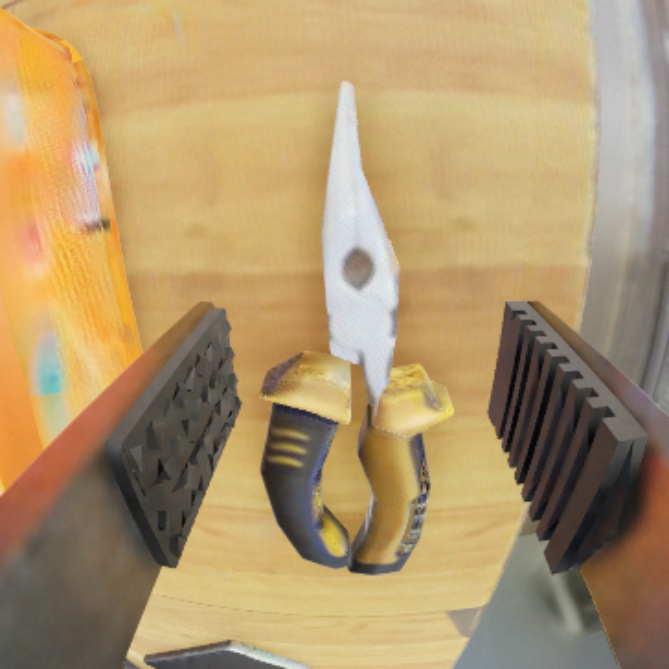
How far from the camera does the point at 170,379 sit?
49 mm

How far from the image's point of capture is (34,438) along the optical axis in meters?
0.09

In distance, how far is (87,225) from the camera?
10.0 centimetres

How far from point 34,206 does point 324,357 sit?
0.09 meters

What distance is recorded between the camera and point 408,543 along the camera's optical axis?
5.63 inches

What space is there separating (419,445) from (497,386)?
0.182 ft

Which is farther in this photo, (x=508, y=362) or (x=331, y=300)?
(x=331, y=300)

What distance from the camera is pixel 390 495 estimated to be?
13.1 cm

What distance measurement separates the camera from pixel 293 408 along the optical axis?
11.9 cm

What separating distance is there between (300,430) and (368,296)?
4.5cm

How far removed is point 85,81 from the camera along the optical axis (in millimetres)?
87

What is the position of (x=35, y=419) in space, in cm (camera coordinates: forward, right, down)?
(8.8, -7.8, 2.6)

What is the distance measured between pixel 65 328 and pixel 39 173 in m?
0.04

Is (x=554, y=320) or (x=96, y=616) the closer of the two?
(x=96, y=616)

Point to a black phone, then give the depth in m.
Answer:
(250,664), 0.234 m

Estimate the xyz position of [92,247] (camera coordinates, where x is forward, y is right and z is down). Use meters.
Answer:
(0.104, -0.070, -0.023)

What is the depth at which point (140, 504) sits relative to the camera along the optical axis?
0.131 feet

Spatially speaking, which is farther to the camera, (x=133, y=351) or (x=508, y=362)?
(x=133, y=351)
